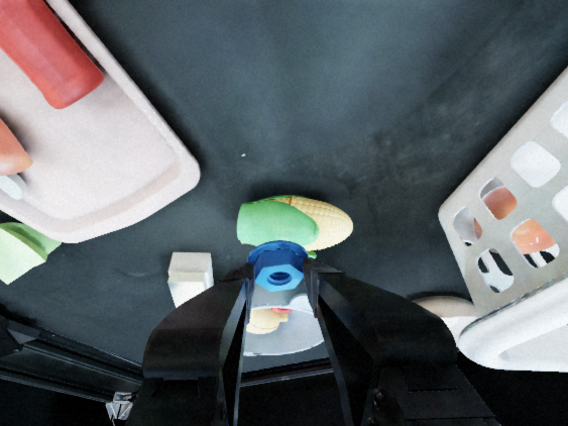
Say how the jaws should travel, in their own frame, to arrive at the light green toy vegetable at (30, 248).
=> 18.6 cm left; 2.6 cm down; 5.8 cm forward.
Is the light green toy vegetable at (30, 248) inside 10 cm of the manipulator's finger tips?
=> Nope.
